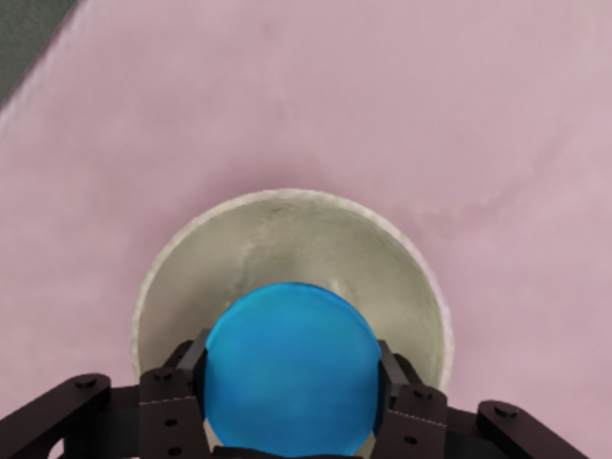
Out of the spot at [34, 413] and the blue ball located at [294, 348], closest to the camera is the spot at [34, 413].
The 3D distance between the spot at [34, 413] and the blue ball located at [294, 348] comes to 2.5 inches.
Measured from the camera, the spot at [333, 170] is 7.5 inches away.
